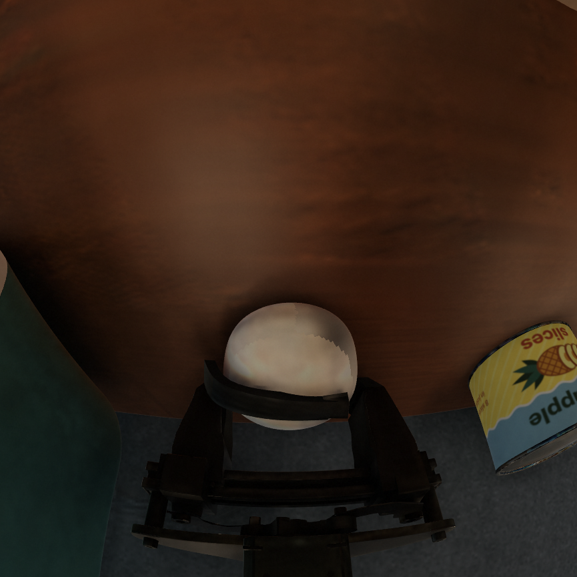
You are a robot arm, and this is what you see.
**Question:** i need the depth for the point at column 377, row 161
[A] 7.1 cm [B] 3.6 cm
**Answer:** [A] 7.1 cm

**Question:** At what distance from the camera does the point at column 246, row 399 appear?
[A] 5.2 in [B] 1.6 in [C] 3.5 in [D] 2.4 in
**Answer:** [C] 3.5 in

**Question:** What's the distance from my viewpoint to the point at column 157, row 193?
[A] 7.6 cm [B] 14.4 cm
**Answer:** [A] 7.6 cm

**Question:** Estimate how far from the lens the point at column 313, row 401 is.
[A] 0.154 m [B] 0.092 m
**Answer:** [B] 0.092 m

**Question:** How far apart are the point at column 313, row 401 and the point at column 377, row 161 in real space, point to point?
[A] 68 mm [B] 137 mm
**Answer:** [A] 68 mm

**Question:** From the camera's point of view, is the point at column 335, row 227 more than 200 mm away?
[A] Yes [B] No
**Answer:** [B] No

